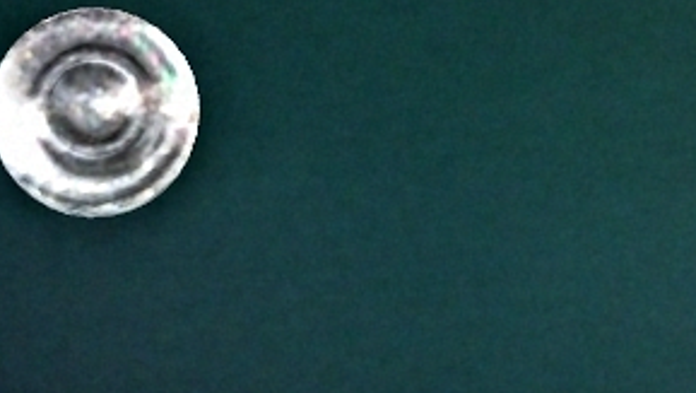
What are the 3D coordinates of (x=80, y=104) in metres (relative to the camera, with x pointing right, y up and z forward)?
(-0.045, 0.015, 0.389)

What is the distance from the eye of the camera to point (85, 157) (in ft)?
1.27

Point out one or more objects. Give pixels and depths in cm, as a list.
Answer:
- round metal disc [92, 90]: 39.0 cm

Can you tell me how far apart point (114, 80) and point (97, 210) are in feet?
0.07

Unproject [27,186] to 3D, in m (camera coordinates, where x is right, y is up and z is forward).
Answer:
(-0.054, 0.002, 0.386)

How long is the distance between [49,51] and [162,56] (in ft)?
0.06

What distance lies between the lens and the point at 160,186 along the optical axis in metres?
0.39

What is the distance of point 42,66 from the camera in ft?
1.27

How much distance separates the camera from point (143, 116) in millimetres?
388

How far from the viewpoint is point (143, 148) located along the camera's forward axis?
1.273ft

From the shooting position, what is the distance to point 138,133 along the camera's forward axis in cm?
38.8

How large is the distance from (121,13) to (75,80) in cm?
1.4

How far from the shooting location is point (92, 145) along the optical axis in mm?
387

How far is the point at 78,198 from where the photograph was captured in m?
0.39
